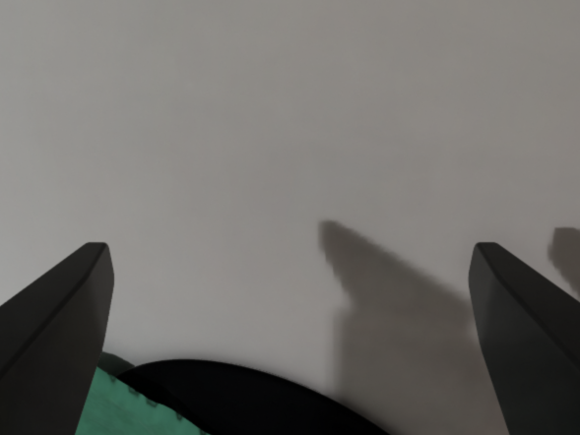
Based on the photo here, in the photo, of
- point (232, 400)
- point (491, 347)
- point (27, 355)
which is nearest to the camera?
point (27, 355)

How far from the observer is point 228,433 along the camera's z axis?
278 mm

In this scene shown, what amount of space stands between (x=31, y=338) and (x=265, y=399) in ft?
0.551

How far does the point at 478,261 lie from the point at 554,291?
20 millimetres

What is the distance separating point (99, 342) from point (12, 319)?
0.087 ft

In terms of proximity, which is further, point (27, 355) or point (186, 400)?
point (186, 400)

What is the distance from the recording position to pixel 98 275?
140 mm

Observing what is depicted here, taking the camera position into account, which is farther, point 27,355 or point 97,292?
point 97,292

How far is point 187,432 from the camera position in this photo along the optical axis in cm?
27.9

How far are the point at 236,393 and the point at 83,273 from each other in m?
0.151

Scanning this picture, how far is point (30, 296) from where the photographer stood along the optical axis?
0.124 metres

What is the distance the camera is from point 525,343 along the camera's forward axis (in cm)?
12.3

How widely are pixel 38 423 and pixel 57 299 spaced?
1.9cm

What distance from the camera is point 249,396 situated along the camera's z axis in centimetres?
27.3

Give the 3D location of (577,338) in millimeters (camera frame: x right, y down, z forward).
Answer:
(41, 17, 112)

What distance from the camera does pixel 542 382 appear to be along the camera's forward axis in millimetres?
118

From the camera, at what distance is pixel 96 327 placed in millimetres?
139

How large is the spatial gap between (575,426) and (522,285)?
27 millimetres

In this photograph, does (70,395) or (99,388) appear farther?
(99,388)

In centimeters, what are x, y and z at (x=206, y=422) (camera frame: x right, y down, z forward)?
(-3.0, 7.4, 28.3)

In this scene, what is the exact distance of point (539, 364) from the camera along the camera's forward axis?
11.8 centimetres

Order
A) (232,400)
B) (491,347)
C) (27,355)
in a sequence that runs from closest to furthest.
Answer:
(27,355), (491,347), (232,400)

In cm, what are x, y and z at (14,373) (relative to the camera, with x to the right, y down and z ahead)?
(-3.8, 2.1, 10.7)
